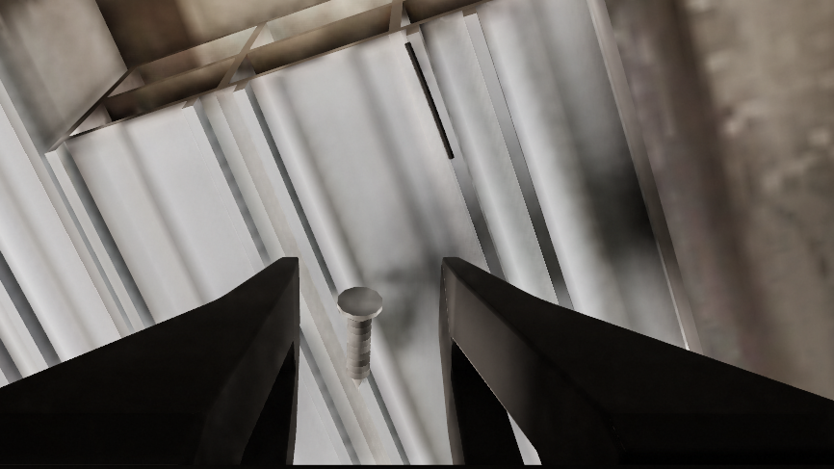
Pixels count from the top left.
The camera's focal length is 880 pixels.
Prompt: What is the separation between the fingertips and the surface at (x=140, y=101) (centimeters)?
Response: I'd put it at 5.7 centimeters.

